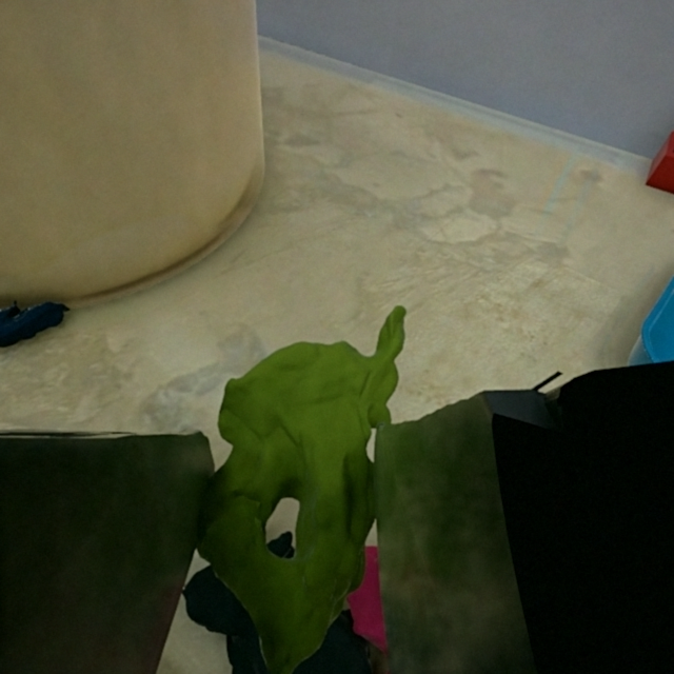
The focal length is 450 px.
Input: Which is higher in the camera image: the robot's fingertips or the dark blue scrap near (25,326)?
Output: the dark blue scrap near (25,326)
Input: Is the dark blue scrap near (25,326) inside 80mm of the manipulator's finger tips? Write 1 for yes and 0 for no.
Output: 0
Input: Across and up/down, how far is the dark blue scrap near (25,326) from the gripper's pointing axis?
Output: 119mm to the left, 36mm down
